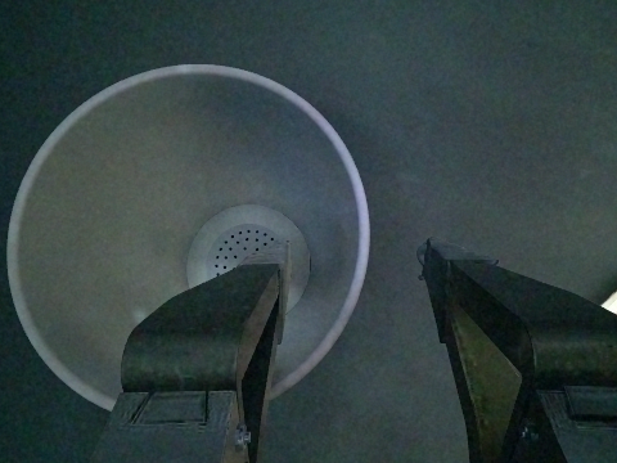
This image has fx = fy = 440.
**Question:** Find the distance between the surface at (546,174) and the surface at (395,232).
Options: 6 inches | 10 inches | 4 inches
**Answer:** 4 inches

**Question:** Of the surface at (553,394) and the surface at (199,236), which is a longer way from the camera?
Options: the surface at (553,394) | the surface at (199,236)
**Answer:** the surface at (199,236)

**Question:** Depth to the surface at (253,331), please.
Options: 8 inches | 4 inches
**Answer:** 4 inches

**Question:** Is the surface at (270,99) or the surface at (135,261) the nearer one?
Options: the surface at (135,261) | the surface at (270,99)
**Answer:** the surface at (270,99)

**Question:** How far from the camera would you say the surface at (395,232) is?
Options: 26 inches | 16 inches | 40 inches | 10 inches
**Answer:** 10 inches

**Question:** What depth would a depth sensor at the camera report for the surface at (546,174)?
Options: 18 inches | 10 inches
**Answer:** 10 inches

